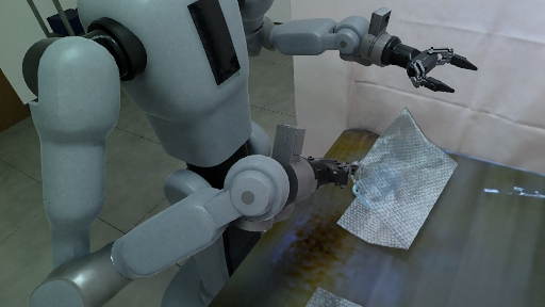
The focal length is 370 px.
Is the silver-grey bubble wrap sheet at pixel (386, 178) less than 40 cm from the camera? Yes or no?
No.
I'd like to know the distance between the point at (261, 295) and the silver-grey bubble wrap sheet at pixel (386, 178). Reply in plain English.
roughly 37.7 cm
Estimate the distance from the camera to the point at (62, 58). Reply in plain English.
The camera is 47.8 cm from the point at (62, 58).
